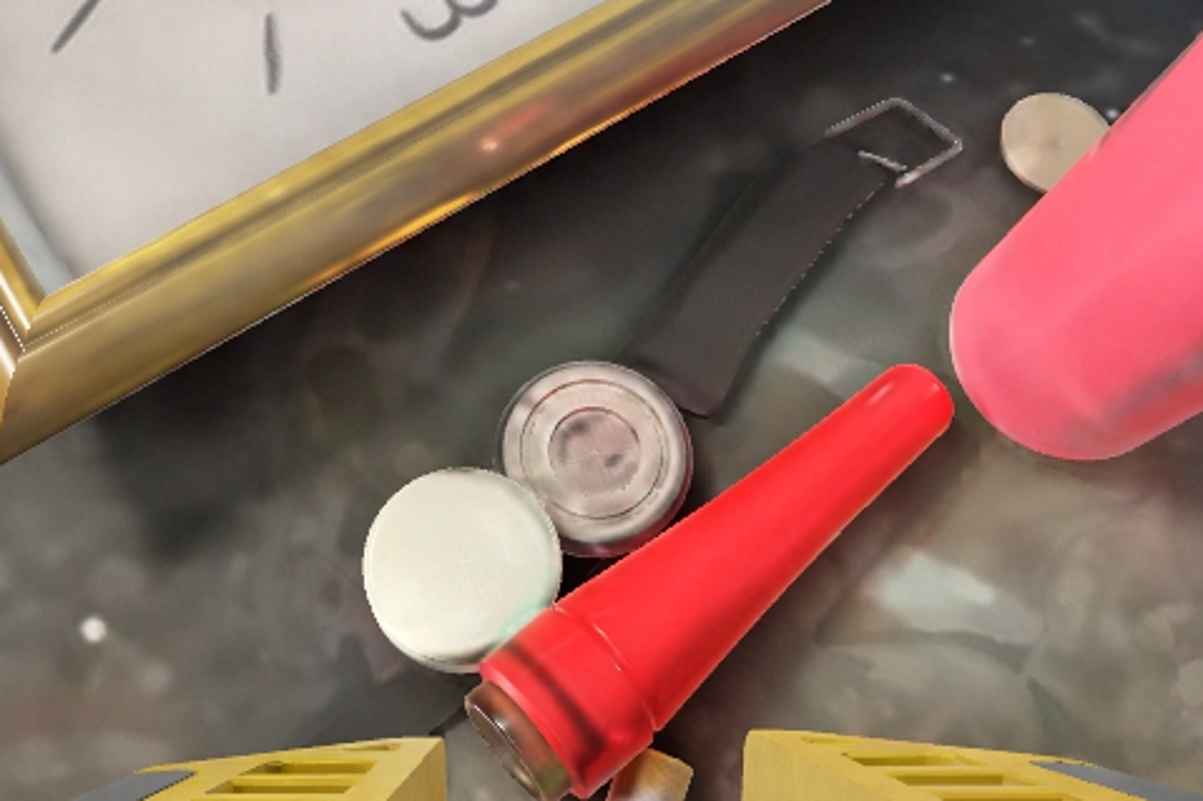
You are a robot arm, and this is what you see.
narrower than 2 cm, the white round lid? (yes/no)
No.
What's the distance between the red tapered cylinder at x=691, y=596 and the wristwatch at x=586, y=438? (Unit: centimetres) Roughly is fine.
5 cm.
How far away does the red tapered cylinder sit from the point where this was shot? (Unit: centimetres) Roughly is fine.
24 cm.
